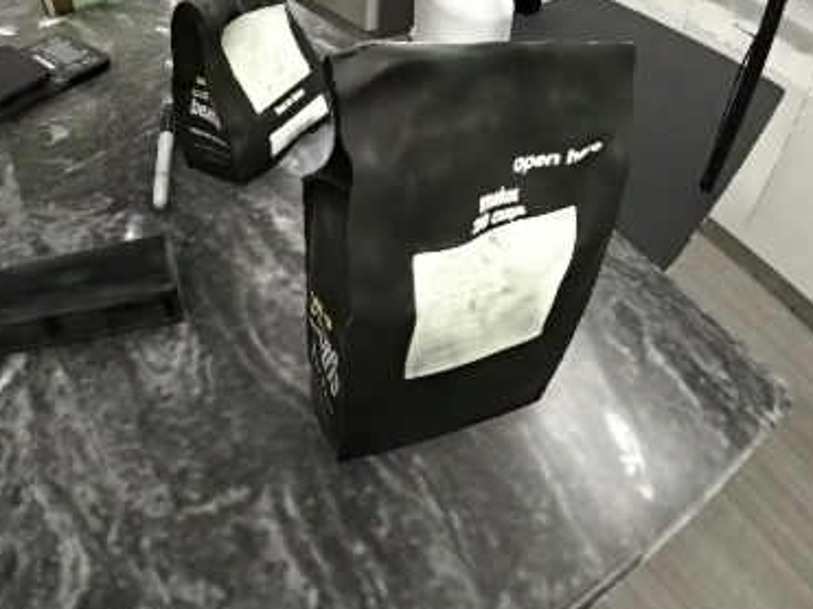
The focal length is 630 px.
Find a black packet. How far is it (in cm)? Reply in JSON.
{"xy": [410, 228], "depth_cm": 21.8}
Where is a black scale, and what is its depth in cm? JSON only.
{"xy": [16, 82], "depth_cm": 53.6}
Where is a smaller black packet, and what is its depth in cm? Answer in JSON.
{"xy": [253, 121], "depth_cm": 43.5}
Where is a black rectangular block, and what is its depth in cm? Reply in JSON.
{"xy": [126, 279], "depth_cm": 35.2}
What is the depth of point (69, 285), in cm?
34.7
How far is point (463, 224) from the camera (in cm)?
23.0
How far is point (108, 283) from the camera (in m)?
0.349
